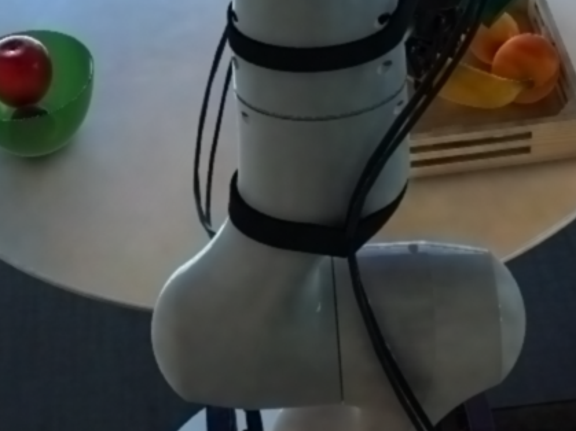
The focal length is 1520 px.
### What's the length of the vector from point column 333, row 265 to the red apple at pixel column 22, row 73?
0.7 m

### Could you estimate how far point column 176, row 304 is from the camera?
1.0 m

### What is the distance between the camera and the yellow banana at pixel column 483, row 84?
1.6 m

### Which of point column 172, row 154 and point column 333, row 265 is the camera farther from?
point column 172, row 154

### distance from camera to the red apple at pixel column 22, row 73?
1.6 m

